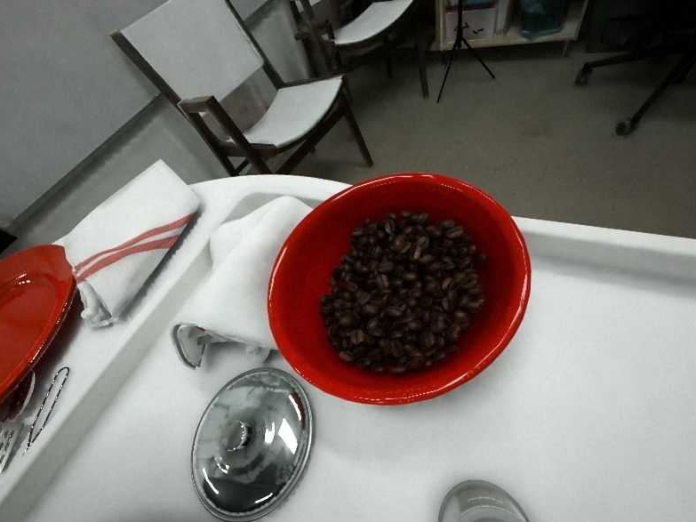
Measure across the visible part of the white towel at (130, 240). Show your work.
Real span ~ 16.2 cm
Edge pixels: (80, 294), (185, 183)
Span in pixels = sqrt((185 - 80)**2 + (294 - 183)**2) = 153 px
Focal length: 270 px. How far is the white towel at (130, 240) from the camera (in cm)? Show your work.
Depth = focal length * real span / span in pixels = 270 * 16.2 / 153 = 28.6 cm
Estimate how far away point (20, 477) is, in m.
0.198
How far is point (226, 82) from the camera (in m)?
1.164
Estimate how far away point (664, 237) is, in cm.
16.3
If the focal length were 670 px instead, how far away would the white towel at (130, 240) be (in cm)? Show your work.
Depth = focal length * real span / span in pixels = 670 * 16.2 / 153 = 70.9 cm
